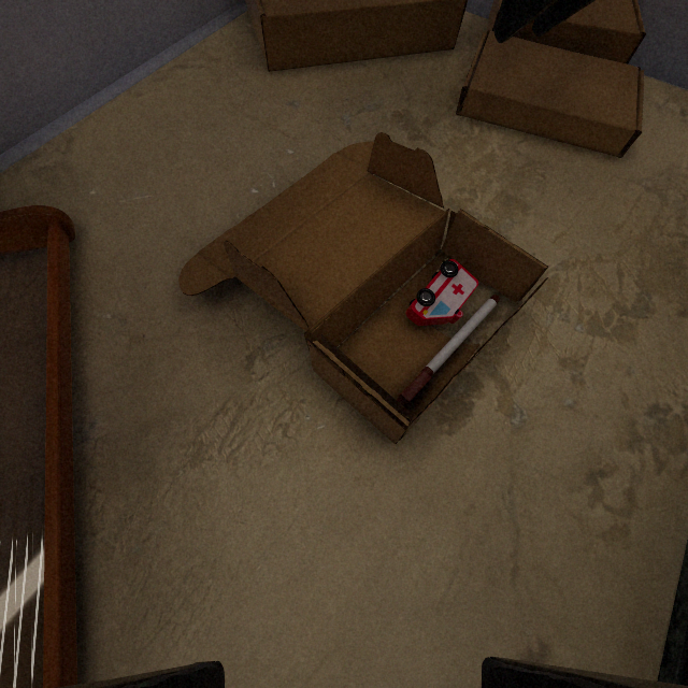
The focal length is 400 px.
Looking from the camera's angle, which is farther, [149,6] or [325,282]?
[149,6]

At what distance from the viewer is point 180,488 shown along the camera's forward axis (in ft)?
0.948

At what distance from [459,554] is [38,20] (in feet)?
2.064

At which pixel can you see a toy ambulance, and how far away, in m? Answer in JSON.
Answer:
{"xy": [440, 309], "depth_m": 0.342}

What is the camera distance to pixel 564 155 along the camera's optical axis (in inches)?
18.42

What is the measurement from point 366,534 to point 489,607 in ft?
0.305

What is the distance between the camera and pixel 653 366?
349mm

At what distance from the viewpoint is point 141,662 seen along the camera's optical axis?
0.801 ft

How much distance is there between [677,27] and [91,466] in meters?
0.867

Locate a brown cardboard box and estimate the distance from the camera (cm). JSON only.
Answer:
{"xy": [343, 256], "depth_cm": 33.4}

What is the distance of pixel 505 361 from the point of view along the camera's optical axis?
0.345 meters

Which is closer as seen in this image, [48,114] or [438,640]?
[438,640]

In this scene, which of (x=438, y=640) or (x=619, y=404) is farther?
(x=619, y=404)

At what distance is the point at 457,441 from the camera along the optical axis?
31.3 centimetres

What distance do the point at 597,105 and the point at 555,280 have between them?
0.240 metres

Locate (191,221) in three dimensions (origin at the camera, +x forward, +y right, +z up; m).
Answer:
(0.400, -0.154, 0.123)

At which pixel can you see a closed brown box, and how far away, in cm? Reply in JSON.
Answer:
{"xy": [602, 97], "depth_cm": 46.5}

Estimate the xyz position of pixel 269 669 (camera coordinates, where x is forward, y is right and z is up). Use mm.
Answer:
(245, -46, -202)

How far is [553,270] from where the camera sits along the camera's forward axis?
0.392 m

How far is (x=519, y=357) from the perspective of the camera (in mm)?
348
